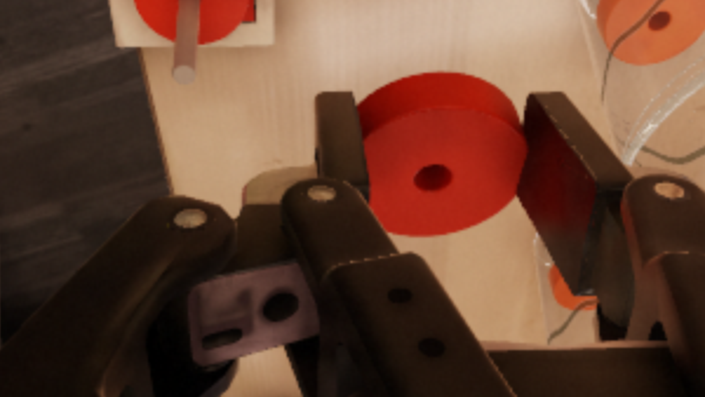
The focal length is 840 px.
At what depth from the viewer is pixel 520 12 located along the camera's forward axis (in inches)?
12.32

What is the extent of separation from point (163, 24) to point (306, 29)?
5.6 cm

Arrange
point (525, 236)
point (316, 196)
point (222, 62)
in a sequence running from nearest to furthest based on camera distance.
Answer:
point (316, 196), point (222, 62), point (525, 236)

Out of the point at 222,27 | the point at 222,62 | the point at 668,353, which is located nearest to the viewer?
the point at 668,353

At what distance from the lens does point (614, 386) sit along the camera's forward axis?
89 mm

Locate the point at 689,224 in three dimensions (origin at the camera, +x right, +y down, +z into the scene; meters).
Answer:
(0.045, 0.003, 0.113)

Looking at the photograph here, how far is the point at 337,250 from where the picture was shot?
0.344 feet

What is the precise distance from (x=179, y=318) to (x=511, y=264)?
12.46 inches

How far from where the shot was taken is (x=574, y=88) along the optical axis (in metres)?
0.340

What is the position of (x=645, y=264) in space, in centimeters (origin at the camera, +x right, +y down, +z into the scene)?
(3.6, 0.8, 10.6)

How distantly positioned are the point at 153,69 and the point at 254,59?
3.8 centimetres

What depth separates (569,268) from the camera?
14.1 centimetres

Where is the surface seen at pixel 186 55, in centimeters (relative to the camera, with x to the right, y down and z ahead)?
(-4.8, -4.1, 24.2)

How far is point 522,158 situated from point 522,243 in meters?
0.247

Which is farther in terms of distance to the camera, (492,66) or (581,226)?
(492,66)

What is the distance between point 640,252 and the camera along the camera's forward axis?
0.359 ft

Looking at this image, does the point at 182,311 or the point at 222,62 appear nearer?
the point at 182,311

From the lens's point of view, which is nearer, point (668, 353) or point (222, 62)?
point (668, 353)

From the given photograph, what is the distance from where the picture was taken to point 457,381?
7.9 cm

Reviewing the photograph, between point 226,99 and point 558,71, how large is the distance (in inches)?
5.11

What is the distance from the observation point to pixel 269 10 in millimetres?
288

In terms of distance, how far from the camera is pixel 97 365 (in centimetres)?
8.5

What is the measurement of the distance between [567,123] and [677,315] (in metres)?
0.060
